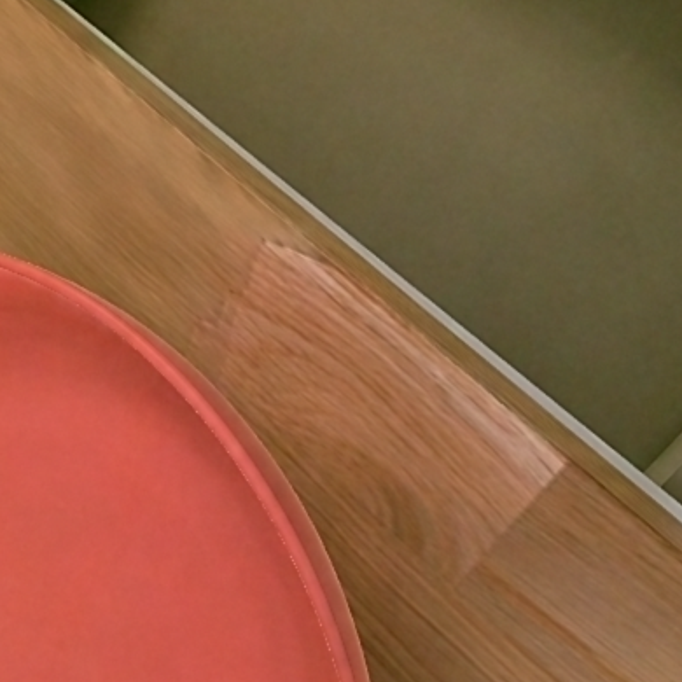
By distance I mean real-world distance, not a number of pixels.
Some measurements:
Point (644,34) and point (340,621) are 32.4 centimeters apart.
In camera coordinates, point (340,621) has a depth of 12.7 centimeters.
The Euclidean distance from point (79,583) to point (394,119) measures 29.3 centimeters.
In terms of distance to the camera, between point (149,18) and point (79,583) the larger belongs to point (149,18).
